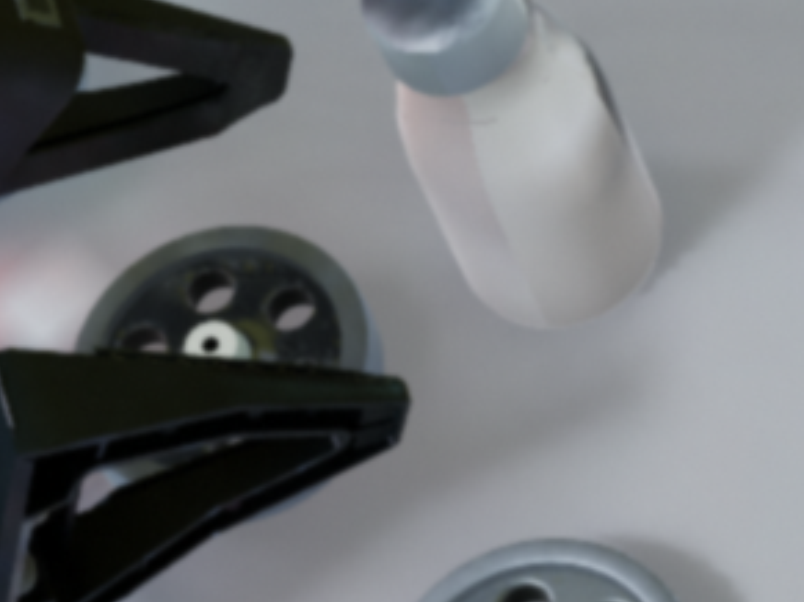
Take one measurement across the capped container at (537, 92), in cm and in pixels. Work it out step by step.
True size ≈ 3.6 cm
Opposite edges: (412, 163), (607, 81)
Apparent size = √((607 - 412)² + (163 - 81)²) = 212 px
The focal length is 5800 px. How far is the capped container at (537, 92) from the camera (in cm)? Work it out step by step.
Depth = focal length × true size / apparent size = 5800 × 3.6 / 212 = 98.5 cm
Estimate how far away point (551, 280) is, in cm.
99.8
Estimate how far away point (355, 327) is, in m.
1.006
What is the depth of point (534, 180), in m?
0.973
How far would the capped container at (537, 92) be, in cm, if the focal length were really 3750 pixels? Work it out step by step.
Depth = focal length × true size / apparent size = 3750 × 3.6 / 212 = 63.7 cm
